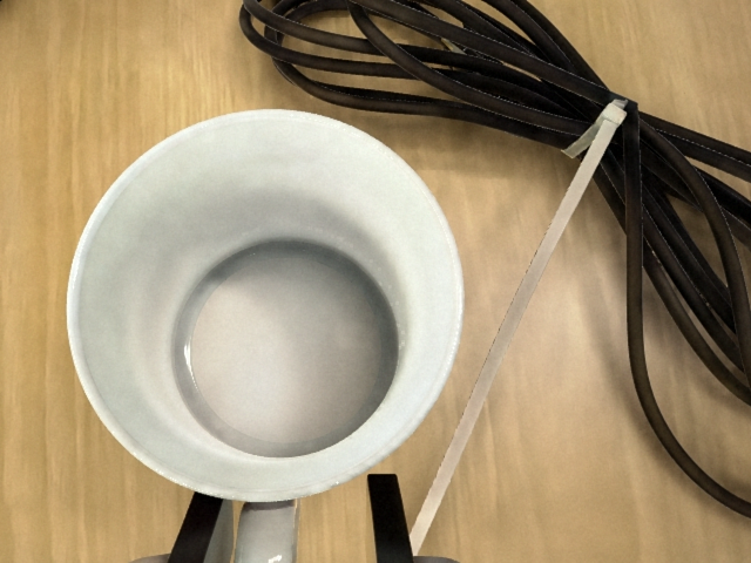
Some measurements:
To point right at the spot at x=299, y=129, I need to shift 0.00 m to the left and 0.09 m up.
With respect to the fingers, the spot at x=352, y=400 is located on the right.
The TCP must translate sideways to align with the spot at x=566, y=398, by 0.10 m to the right.
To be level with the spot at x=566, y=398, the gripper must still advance 0.08 m.
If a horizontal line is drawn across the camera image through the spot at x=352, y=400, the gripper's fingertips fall below it.
